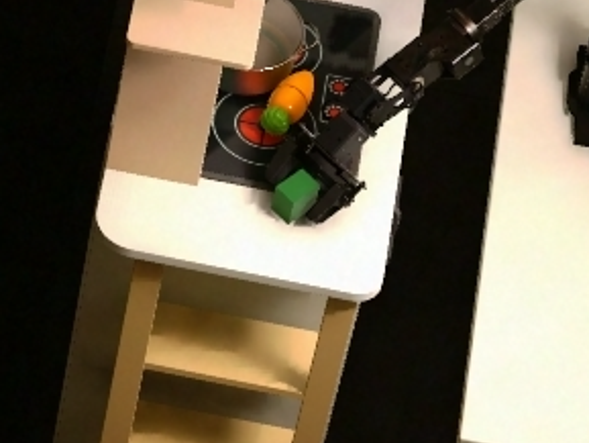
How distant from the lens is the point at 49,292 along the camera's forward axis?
482.2cm

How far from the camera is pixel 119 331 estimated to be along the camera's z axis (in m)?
4.415

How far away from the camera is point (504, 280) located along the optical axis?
14.327 ft

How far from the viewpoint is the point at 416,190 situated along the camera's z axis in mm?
5017

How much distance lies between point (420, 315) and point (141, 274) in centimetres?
74.8

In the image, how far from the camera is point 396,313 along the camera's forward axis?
4889mm

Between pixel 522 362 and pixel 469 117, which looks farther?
pixel 469 117

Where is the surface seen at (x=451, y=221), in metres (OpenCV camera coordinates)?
(0.187, 0.000, 4.994)

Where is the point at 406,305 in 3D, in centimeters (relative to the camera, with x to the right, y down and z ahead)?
(13.1, 9.8, 489.9)

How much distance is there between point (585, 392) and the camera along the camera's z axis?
4.286 metres

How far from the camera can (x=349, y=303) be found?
13.786ft

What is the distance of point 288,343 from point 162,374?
6.77 inches

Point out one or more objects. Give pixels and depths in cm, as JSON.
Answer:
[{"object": "green block", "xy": [288, 205], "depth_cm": 419.4}]

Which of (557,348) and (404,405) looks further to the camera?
(404,405)

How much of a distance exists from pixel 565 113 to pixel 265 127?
16.50 inches

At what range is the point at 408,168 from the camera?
503.9 centimetres

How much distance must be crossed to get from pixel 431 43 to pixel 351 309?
10.91 inches
